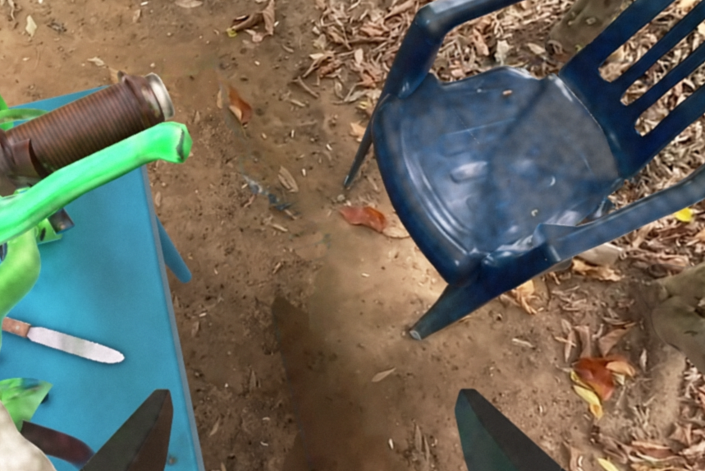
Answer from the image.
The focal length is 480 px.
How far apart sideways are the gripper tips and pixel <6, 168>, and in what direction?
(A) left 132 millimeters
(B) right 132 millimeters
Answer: (A)
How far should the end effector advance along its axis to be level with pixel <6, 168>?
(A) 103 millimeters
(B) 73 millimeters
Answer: (A)
